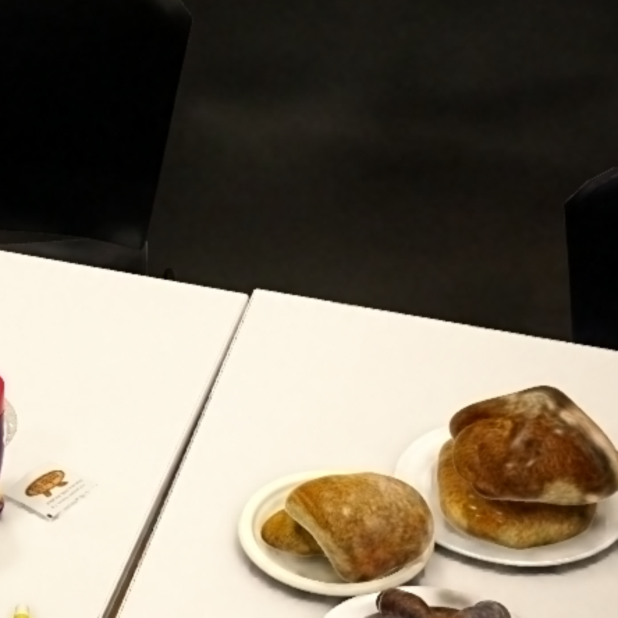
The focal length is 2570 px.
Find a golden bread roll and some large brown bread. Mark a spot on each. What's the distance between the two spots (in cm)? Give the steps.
Golden bread roll: at (354, 511), depth ≈ 190.9 cm
Large brown bread: at (503, 429), depth ≈ 197.0 cm
Gap across the image ≈ 13.3 cm
Depth gap = 197.0 − 190.9 = 6.1 cm
Straight-line distance = √(gap across the image² + depth gap²) = √(13.3² + 6.1²) = 14.6 cm
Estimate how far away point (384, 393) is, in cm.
216.1
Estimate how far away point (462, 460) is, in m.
1.968
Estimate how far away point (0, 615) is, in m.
1.907
